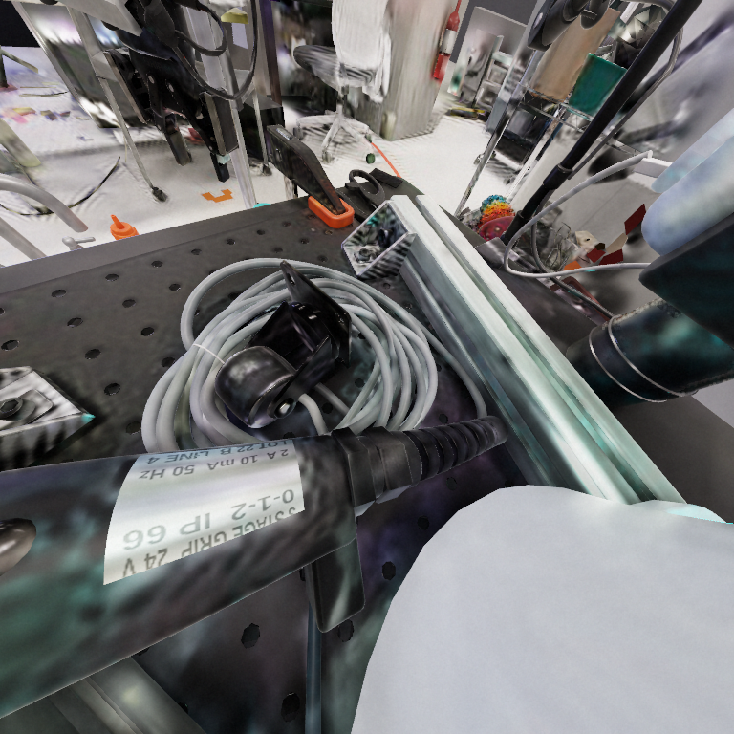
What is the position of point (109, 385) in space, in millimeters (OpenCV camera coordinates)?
(-131, 9, 113)

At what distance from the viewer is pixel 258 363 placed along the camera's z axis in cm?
9.4

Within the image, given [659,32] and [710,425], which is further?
[710,425]

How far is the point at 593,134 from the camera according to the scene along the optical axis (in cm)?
17.9

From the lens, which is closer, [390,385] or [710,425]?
[390,385]

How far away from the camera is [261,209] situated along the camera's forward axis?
21.5 centimetres

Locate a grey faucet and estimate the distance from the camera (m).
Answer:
[22, 186], 0.300 m

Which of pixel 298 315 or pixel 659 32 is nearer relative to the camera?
pixel 298 315

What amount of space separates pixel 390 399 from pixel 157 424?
0.311ft

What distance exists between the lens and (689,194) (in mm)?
101

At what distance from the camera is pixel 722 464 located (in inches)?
7.10

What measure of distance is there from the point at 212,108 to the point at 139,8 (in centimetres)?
10.4

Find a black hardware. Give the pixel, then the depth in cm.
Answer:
(250, 375), 9.1 cm

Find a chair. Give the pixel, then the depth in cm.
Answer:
(362, 52), 138.1 cm

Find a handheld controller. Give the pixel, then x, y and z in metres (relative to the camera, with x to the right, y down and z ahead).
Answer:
(103, 555), at (-0.049, 0.035, 0.041)

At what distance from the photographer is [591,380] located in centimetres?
17.9

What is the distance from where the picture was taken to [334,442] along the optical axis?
3.04 inches

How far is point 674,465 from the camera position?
0.560 feet

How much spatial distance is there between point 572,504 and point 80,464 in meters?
0.130

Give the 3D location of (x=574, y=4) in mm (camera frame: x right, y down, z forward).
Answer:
(189, -329, 201)

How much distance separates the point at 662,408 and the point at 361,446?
0.958ft
